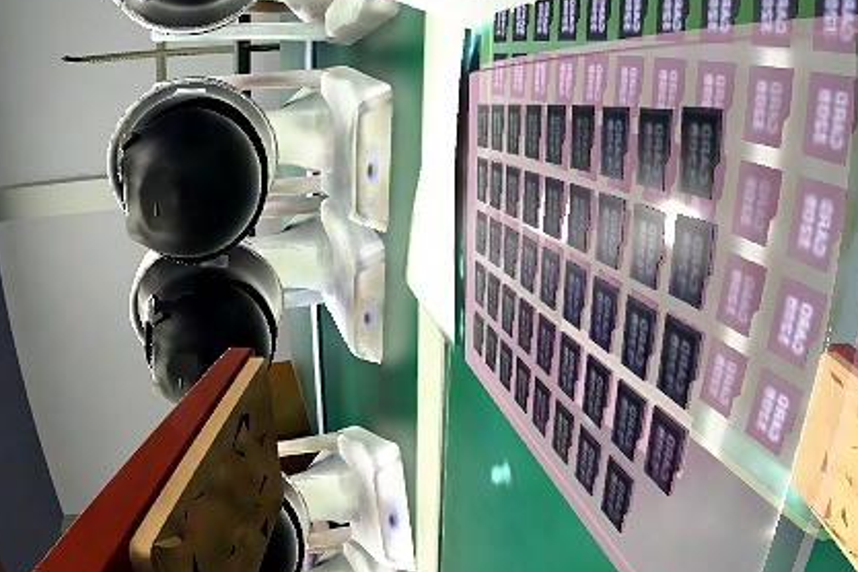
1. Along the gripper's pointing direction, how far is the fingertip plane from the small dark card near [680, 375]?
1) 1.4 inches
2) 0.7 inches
2
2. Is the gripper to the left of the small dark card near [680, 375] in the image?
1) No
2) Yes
2
